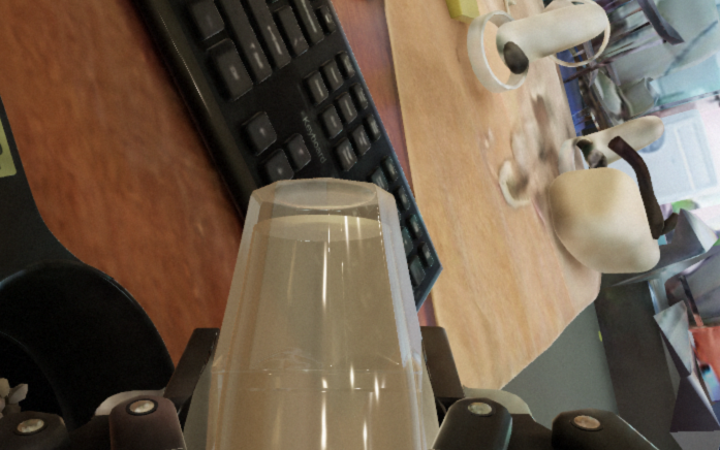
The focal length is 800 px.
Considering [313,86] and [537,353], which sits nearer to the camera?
[313,86]

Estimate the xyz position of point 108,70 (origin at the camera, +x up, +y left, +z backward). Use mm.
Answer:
(58, 95, -298)

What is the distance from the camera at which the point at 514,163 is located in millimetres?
786

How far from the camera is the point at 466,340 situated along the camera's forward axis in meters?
0.56

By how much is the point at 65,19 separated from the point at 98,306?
11.6cm

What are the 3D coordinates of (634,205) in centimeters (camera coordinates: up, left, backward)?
(2.0, -28.0, -81.6)

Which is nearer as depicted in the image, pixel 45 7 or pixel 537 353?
pixel 45 7

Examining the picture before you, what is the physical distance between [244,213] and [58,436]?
0.21 m

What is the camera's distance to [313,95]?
0.40 m

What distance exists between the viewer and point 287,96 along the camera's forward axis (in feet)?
1.25

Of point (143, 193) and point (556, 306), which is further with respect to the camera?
point (556, 306)

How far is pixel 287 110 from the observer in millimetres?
380

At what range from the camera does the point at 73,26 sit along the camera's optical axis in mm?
287

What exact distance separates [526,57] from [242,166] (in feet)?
1.37

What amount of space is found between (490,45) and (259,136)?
0.50m

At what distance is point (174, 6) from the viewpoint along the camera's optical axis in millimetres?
324

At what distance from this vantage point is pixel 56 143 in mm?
268
